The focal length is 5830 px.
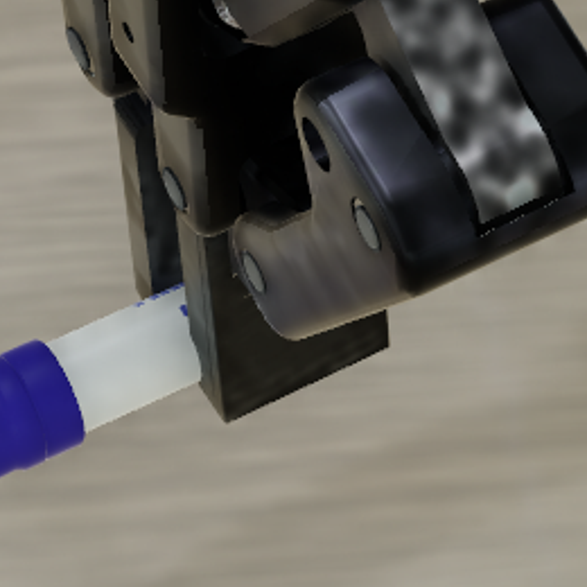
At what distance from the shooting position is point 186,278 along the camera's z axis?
2.121ft

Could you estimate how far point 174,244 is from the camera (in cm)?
65.6

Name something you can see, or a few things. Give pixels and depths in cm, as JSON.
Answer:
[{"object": "marker", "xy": [120, 342], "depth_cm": 65.4}]

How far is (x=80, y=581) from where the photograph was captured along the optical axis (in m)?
0.703

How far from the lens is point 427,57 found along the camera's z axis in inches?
22.07

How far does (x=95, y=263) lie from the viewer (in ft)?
2.384

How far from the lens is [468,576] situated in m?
0.701

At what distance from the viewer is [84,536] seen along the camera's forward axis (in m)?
0.707

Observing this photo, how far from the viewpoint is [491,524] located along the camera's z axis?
0.705m
